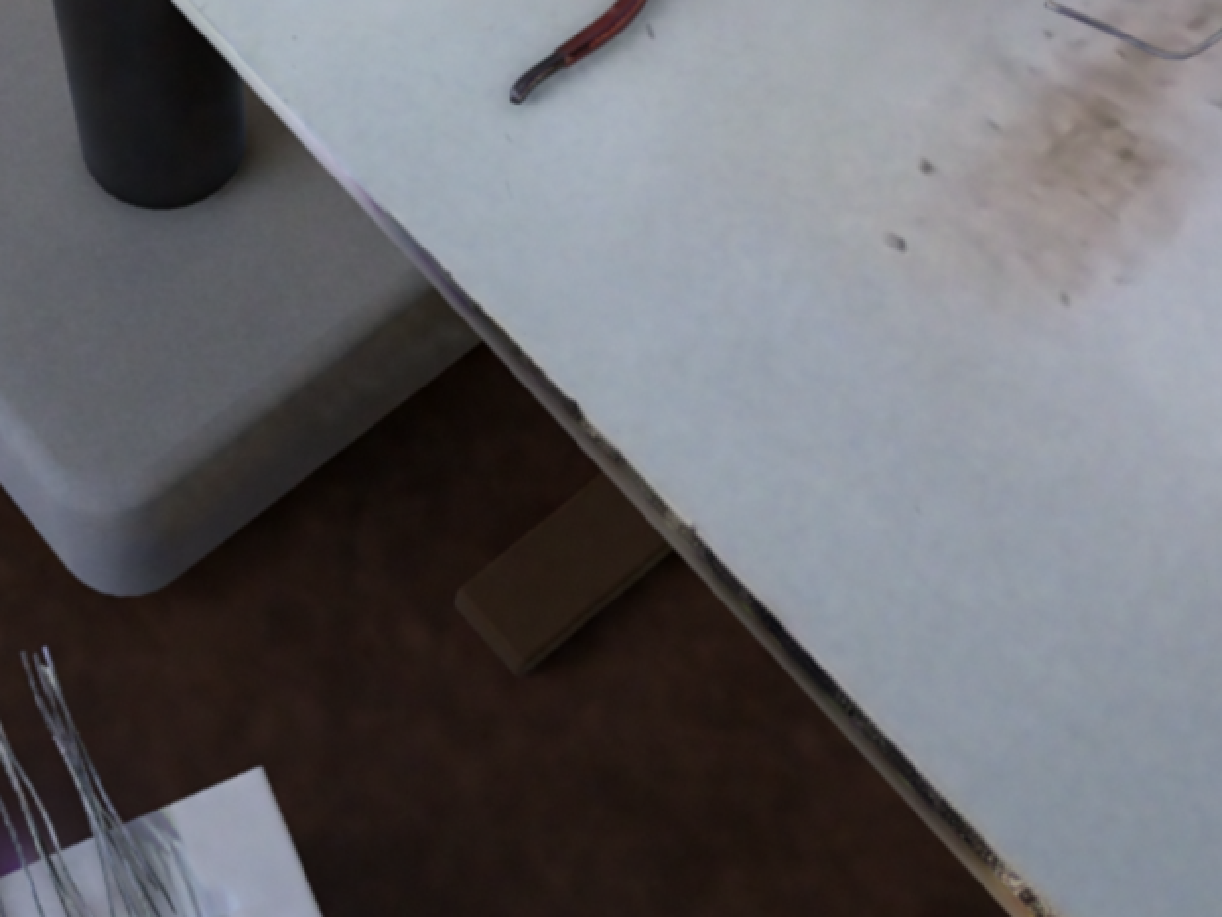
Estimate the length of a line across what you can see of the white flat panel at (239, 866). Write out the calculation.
True size ≈ 9.9 cm
Endpoints: (154, 901), (293, 845)
Size in the image = √((293 − 154)² + (901 − 845)²) = 150 px
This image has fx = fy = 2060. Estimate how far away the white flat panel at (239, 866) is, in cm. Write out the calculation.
Depth = focal length × true size ÷ size in the image = 2060 × 9.9 ÷ 150 = 136.0 cm
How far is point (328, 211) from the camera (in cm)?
157.4
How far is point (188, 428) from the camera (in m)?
1.49
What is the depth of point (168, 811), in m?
1.41
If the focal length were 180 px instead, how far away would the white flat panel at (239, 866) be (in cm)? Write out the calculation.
Depth = focal length × true size ÷ size in the image = 180 × 9.9 ÷ 150 = 11.9 cm
